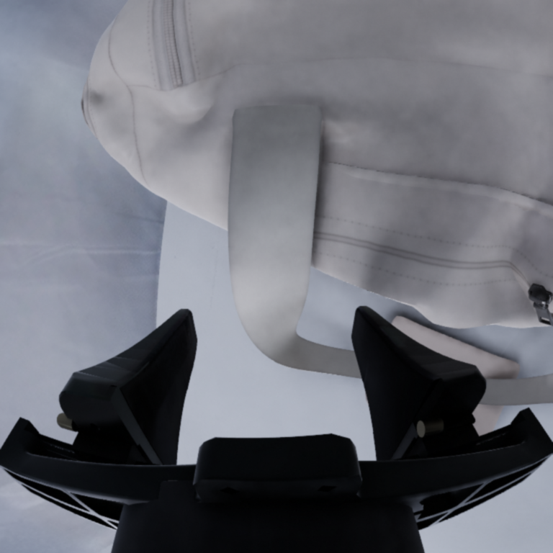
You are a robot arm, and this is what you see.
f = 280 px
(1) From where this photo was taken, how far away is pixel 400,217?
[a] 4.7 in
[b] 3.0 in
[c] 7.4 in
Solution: a
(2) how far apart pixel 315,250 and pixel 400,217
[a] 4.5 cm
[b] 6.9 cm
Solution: a
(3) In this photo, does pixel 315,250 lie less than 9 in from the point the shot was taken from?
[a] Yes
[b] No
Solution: a
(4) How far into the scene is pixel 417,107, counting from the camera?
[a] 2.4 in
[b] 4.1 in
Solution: b
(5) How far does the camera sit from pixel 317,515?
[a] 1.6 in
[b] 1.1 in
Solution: b
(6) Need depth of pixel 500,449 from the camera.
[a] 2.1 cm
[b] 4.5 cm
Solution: b
